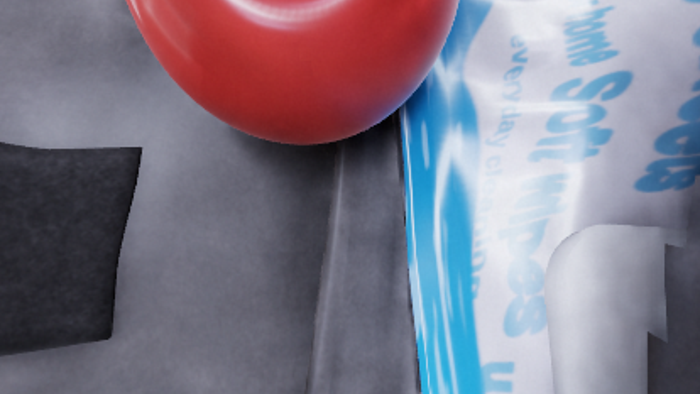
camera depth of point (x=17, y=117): 8.4 cm
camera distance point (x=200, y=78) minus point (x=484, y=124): -4.7 cm
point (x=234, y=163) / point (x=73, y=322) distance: 6.7 cm
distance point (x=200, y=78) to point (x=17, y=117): 8.0 cm
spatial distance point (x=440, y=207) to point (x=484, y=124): 3.2 cm
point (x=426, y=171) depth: 10.2 cm
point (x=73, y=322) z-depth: 8.7 cm
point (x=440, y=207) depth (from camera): 10.0 cm
